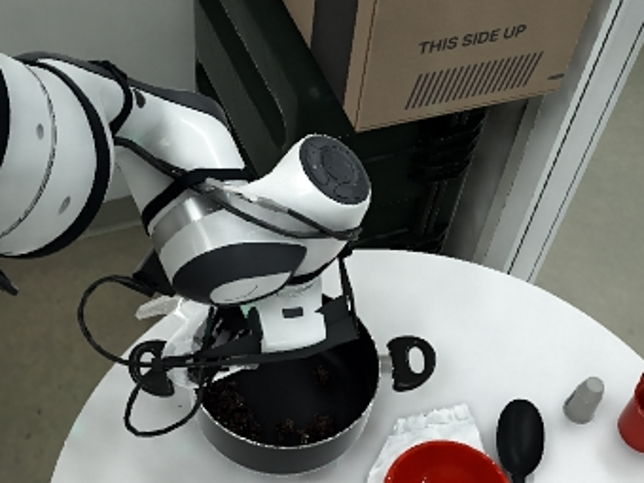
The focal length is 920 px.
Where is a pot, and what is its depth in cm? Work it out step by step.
Pixel: (290, 400)
Edge pixels: (215, 448), (433, 349)
Size in the image = √((433 − 215)² + (448 − 349)²) = 239 px
Real size ≈ 30.5 cm
Distance from the camera = focal length × real size ÷ size in the image = 920 × 30.5 ÷ 239 = 117.4 cm
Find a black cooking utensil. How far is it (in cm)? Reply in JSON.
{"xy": [525, 436], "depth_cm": 124.7}
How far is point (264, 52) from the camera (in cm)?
142.0
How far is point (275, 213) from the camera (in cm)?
71.8
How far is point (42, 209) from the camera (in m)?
0.51
